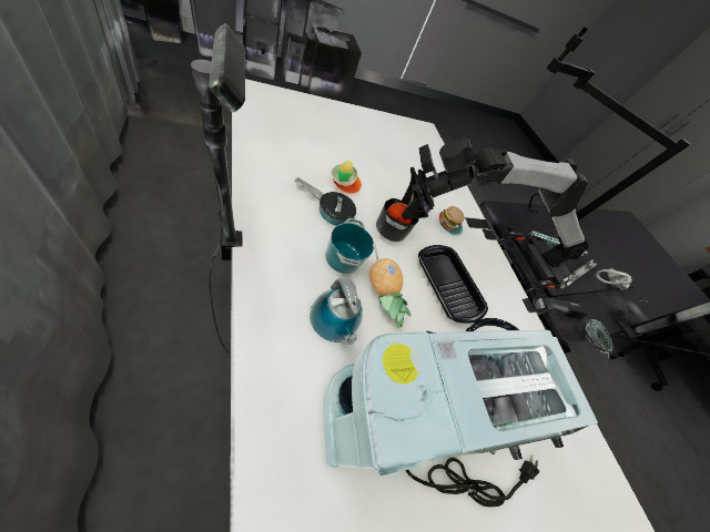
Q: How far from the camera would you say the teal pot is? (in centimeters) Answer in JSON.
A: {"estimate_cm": 78.0}
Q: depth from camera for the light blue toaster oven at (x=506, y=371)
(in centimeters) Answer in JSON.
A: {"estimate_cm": 68.7}
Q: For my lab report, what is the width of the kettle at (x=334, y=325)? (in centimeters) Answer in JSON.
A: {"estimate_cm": 11.8}
